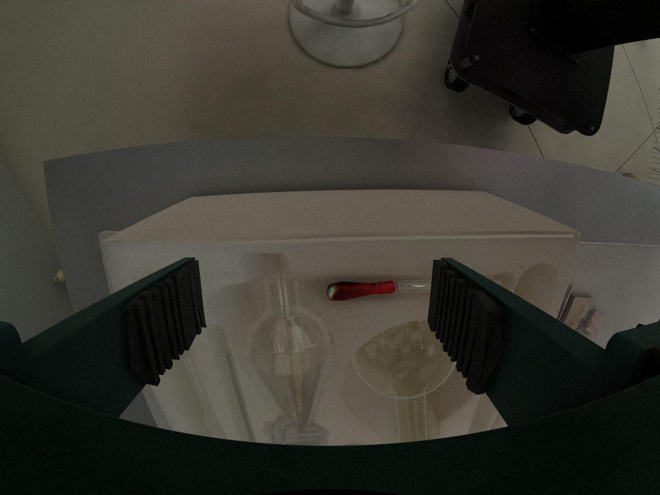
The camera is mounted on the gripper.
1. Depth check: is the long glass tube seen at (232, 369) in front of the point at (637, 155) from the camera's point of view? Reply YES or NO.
YES
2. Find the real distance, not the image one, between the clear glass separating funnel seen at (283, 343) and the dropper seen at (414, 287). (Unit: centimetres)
8.1
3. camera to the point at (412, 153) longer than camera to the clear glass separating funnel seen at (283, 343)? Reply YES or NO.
YES
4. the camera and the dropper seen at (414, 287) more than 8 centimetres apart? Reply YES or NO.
YES
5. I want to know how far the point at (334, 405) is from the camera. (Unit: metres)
0.212
